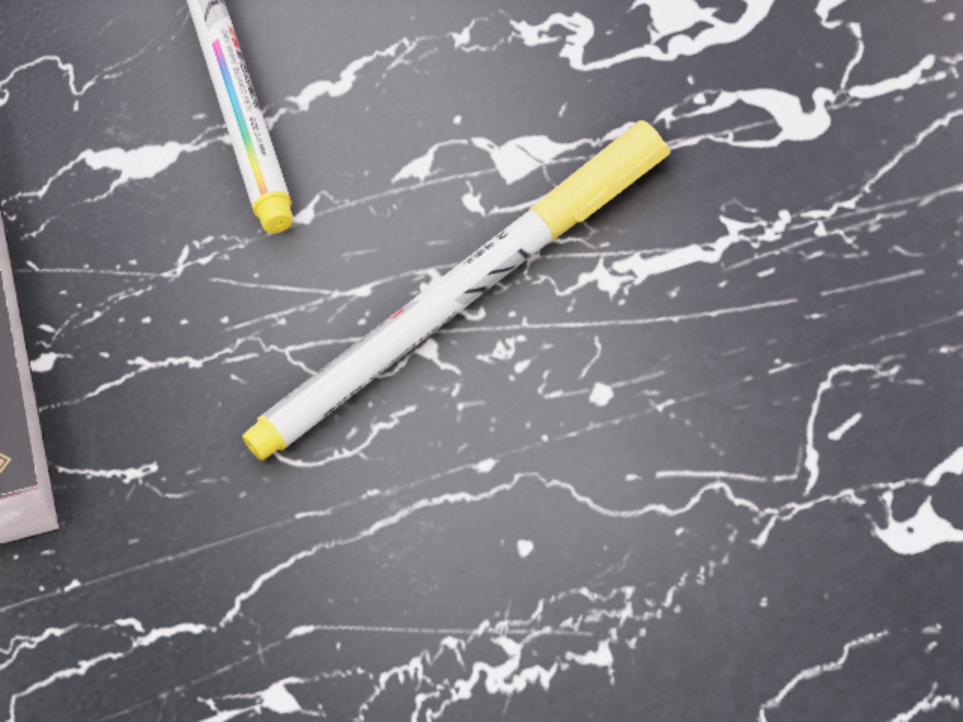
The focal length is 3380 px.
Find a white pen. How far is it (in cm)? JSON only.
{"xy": [270, 182], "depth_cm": 92.7}
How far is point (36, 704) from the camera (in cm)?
86.8
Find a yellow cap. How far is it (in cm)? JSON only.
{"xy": [587, 199], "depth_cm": 91.4}
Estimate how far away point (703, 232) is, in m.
0.914
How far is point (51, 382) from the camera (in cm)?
91.7
